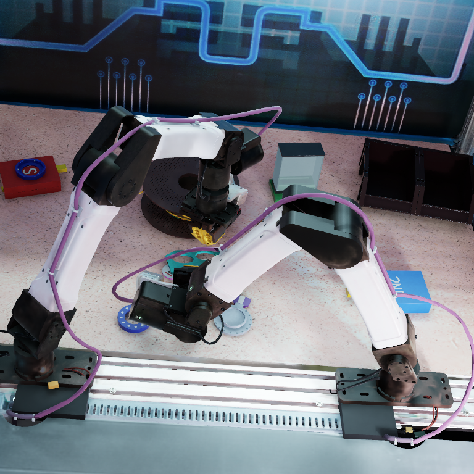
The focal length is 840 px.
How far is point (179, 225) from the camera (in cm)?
172.5
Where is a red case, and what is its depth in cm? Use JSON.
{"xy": [16, 189], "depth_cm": 172.0}
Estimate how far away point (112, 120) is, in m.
1.25
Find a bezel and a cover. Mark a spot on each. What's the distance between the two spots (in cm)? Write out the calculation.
Bezel: at (22, 176), depth ≈ 172.9 cm
Cover: at (296, 160), depth ≈ 176.2 cm
Difference across the image ≈ 56.5 cm
Depth difference = 176.2 − 172.9 = 3.3 cm
Total distance = √(difference across the image² + depth difference²) = √(56.5² + 3.3²) = 56.6 cm
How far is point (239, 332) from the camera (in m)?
1.53
